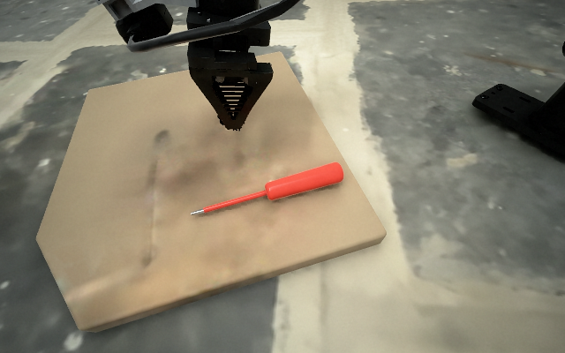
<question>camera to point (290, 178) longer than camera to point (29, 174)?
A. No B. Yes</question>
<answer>A. No</answer>
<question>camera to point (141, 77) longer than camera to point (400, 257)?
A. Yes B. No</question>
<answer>A. Yes</answer>
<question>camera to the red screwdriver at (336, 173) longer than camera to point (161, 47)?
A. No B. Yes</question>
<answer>B. Yes</answer>
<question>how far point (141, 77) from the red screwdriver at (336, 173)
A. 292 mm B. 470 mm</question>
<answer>B. 470 mm</answer>
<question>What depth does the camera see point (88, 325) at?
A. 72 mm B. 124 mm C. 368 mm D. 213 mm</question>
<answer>D. 213 mm</answer>
